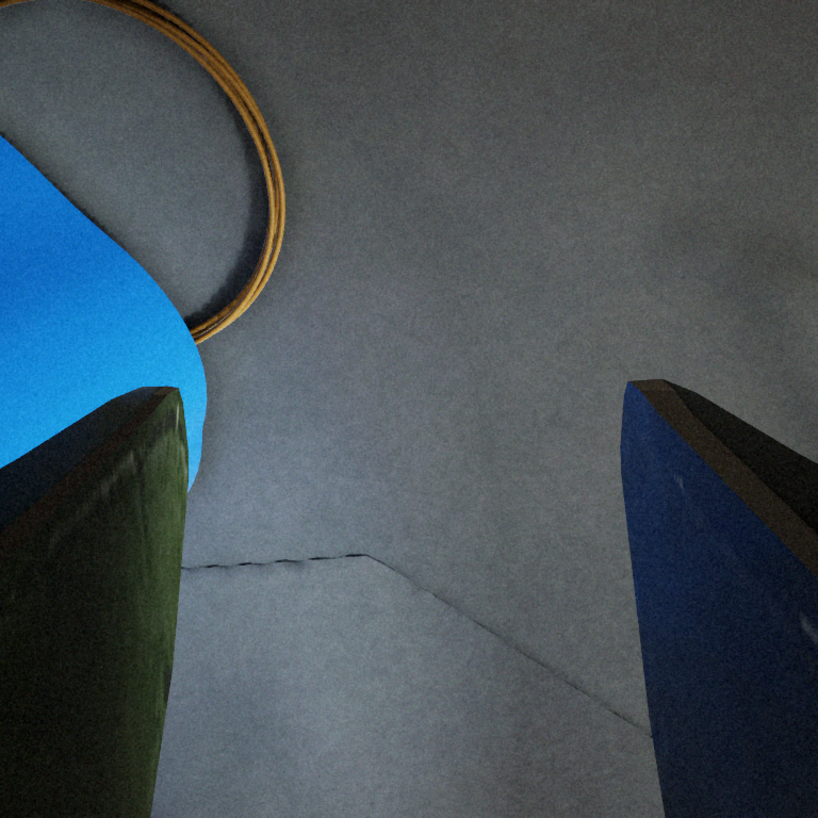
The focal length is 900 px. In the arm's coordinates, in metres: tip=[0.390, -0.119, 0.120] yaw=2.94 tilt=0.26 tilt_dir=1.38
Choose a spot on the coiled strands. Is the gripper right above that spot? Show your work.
Coiled strands: pixel (229, 85)
Going straight down, the gripper lands at: (408, 81)
Error right in the picture ≈ -0.054 m
Error up in the picture ≈ -0.001 m
Picture right, in the arm's axes = (cos(yaw), sin(yaw)) = (cos(2.94), sin(2.94)) = (-0.980, 0.200)
Picture up, in the arm's axes = (-sin(yaw), cos(yaw)) = (-0.200, -0.980)
Move = error right × picture right + error up × picture up = -0.054 × (-0.980, 0.200) + (-0.001) × (-0.200, -0.980) = (0.053, -0.010) m
Target = tip + move = (0.390, -0.119) + (0.053, -0.010) = (0.443, -0.129) m
Length of the move = √(0.053² + (-0.010)²) = 0.054 m
Lined up (within 0.02 m)? 0.054 ≥ 0.02, so no
